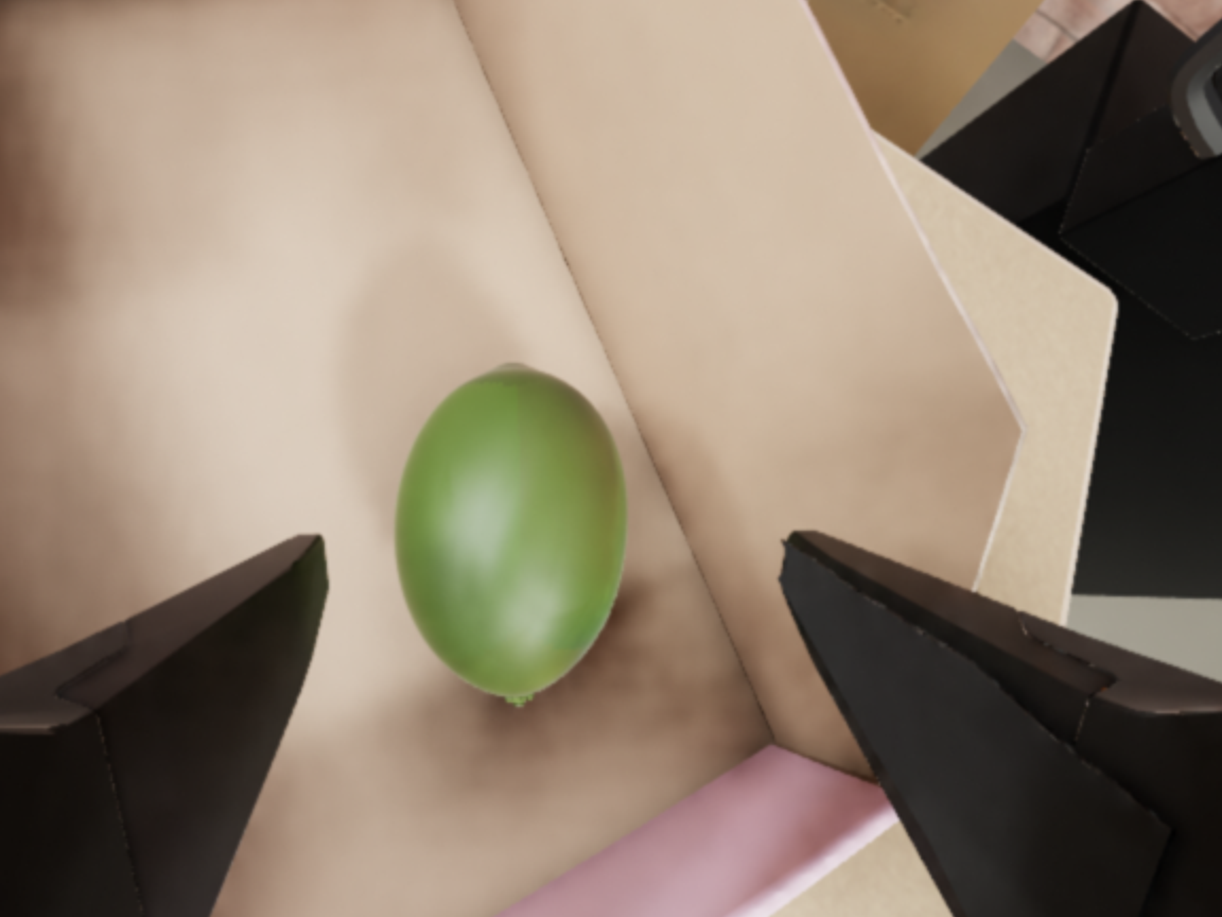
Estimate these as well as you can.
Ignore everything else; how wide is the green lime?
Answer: 5.6 cm
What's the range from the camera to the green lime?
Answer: 13.2 cm
